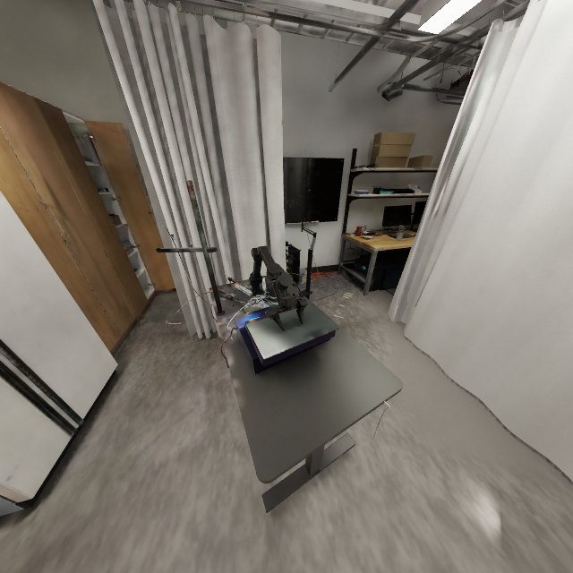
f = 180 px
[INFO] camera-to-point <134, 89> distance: 1208 millimeters.
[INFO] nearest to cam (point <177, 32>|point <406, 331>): Point <177, 32>.
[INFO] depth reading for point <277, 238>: 1873 millimeters.
